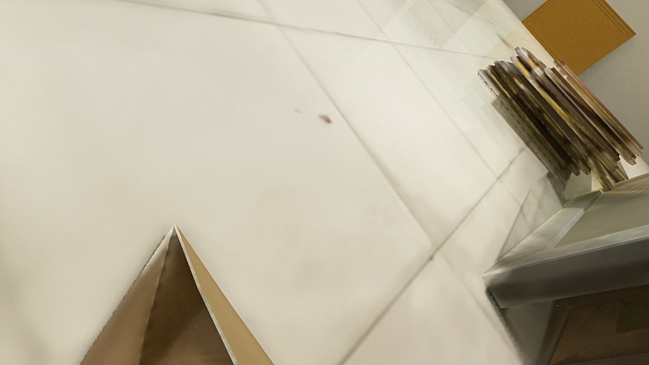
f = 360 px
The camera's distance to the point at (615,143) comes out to eighty-four centimetres.
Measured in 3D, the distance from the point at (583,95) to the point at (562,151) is nineteen centimetres.
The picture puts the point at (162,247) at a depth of nineteen centimetres.
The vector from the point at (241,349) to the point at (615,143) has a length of one hundred one centimetres.
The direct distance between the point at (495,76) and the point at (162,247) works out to one hundred six centimetres.
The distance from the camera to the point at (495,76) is one hundred two centimetres.
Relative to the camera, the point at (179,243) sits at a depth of nineteen centimetres.
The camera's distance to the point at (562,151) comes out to ninety-seven centimetres.
